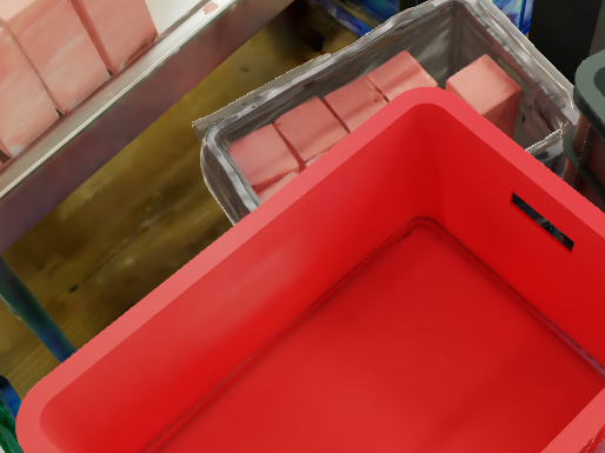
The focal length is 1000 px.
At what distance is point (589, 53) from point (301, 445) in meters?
0.98

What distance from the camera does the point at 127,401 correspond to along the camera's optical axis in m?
0.98

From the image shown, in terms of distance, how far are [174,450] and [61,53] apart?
1.790 ft

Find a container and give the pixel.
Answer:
[453, 34]

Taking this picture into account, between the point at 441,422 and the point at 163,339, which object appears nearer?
the point at 163,339

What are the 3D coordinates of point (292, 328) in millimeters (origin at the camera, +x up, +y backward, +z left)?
(-118, -1150, 11)

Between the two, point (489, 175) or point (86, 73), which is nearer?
point (489, 175)

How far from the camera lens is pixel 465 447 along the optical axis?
41.93 inches

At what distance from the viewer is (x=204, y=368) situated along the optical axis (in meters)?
1.06

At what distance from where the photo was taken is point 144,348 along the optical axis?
930 millimetres

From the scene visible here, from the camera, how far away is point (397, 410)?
1092mm

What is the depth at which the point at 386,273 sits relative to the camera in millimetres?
1173

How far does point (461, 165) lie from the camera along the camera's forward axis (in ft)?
3.39

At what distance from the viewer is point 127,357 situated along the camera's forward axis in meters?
0.92

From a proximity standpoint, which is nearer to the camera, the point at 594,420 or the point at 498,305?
the point at 594,420

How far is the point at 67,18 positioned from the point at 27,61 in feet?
0.25

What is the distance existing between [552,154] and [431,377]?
536mm

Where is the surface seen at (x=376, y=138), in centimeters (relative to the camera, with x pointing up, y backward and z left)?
(8.7, -97.6, -7.2)
